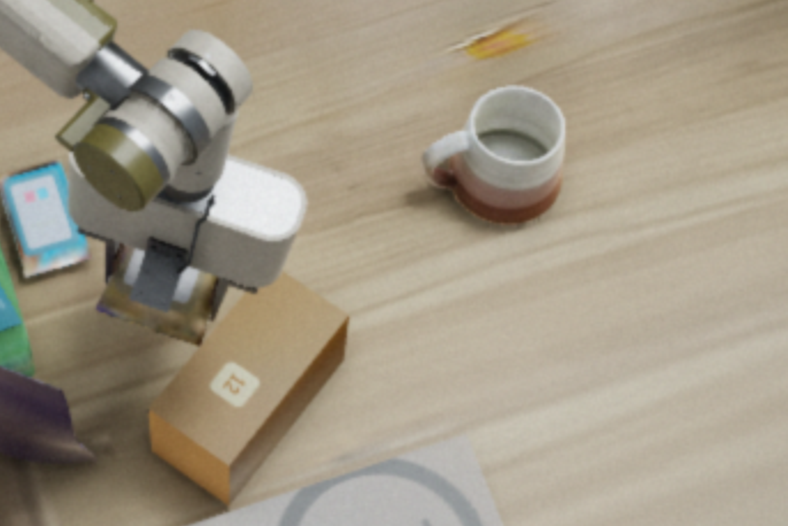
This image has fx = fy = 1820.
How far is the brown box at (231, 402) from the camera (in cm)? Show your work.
True size: about 16.6 cm
Opposite edges: (179, 469), (317, 294)
Size in pixels = sqrt((317 - 179)^2 + (469 - 294)^2) = 223 px
Distance = focal length * true size / size in pixels = 1820 * 16.6 / 223 = 135.5 cm
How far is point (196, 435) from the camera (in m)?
1.300
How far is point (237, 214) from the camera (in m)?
1.135
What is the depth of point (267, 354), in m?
1.332
